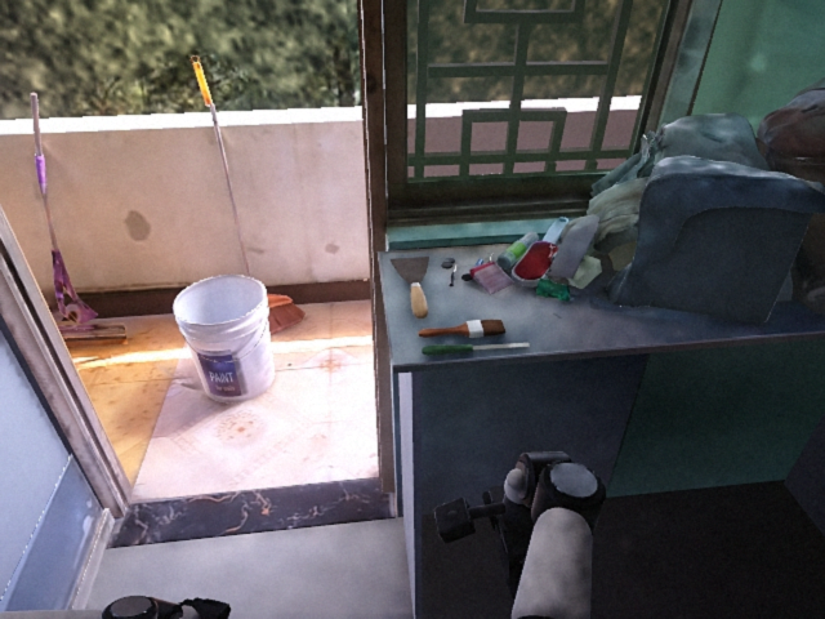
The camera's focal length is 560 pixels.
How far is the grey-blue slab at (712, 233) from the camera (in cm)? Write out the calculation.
Physical size ~ 24.7 cm
Opposite edges: (696, 313), (728, 162)
Apparent size = sqrt((728 - 696)**2 + (313 - 162)**2) = 154 px
Distance from the camera = focal length * physical size / apparent size = 560 * 24.7 / 154 = 89.8 cm
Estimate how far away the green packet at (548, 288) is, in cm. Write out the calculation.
Physical size ~ 5.5 cm
Opposite edges: (537, 286), (569, 292)
Apparent size = sqrt((569 - 537)**2 + (292 - 286)**2) = 33 px
Distance from the camera = focal length * physical size / apparent size = 560 * 5.5 / 33 = 93.3 cm
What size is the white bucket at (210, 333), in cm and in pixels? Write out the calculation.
Physical size ~ 46.2 cm
Opposite edges: (211, 277), (252, 398)
Apparent size = sqrt((252 - 211)**2 + (398 - 277)**2) = 128 px
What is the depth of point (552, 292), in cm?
98.0
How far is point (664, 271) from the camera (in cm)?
91.5
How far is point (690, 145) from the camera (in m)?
1.003
